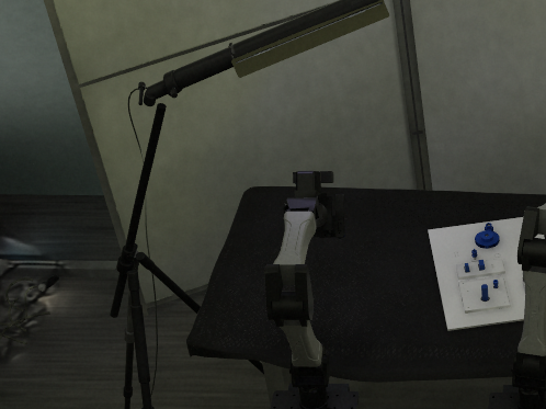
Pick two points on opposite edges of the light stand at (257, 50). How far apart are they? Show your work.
Physical span: about 60.0 cm
Edge pixels: (139, 98), (383, 1)
Apparent span = sqrt((383 - 139)^2 + (98 - 1)^2) = 263 px
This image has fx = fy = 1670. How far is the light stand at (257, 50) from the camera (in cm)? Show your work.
Depth = focal length * physical span / apparent span = 1670 * 60.0 / 263 = 381.0 cm
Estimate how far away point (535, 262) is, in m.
3.605
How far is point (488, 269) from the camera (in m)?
4.122
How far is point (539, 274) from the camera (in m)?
3.611
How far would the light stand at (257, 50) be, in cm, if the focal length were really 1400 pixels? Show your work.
Depth = focal length * physical span / apparent span = 1400 * 60.0 / 263 = 319.4 cm
